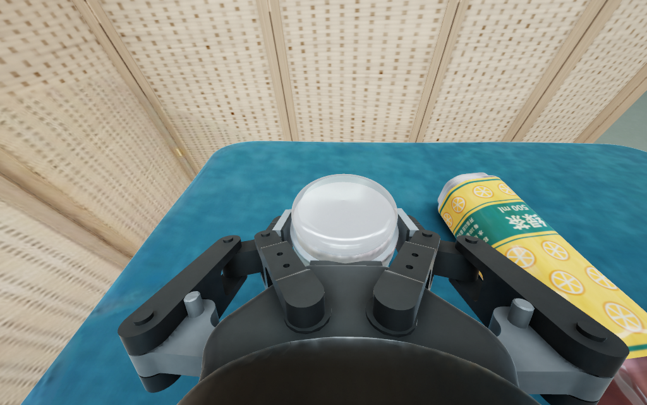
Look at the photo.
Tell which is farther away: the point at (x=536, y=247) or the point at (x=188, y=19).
The point at (x=188, y=19)

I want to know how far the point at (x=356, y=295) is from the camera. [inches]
Approximately 2.8 inches

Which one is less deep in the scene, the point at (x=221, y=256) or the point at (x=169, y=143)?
The point at (x=221, y=256)

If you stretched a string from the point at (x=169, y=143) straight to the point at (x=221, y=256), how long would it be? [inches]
Approximately 38.8 inches

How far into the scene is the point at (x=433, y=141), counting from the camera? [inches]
Approximately 31.4 inches

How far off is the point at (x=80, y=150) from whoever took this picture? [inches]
Approximately 20.6 inches

